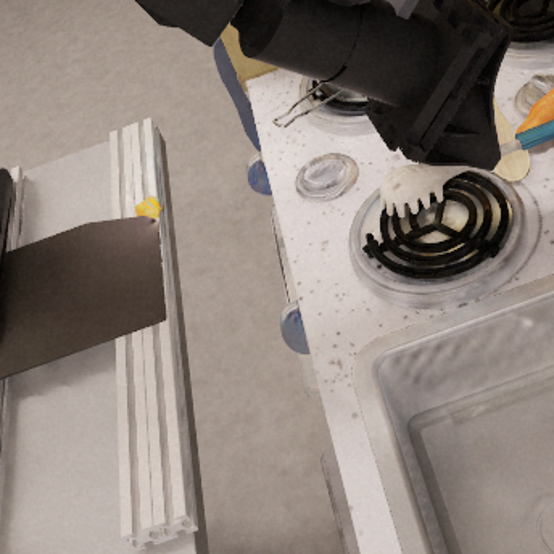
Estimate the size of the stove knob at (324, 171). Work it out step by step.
Physical size ~ 3.5 cm
Endpoints: (302, 179), (344, 165)
Size in pixels = sqrt((344 - 302)**2 + (179 - 165)**2) = 44 px
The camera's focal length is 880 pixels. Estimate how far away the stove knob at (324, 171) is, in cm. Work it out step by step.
Distance = focal length * physical size / size in pixels = 880 * 3.5 / 44 = 70.0 cm
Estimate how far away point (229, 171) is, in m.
1.744
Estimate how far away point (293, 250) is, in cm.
67.3
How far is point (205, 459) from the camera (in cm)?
128.5
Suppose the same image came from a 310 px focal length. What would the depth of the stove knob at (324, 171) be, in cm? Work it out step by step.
Distance = focal length * physical size / size in pixels = 310 * 3.5 / 44 = 24.7 cm
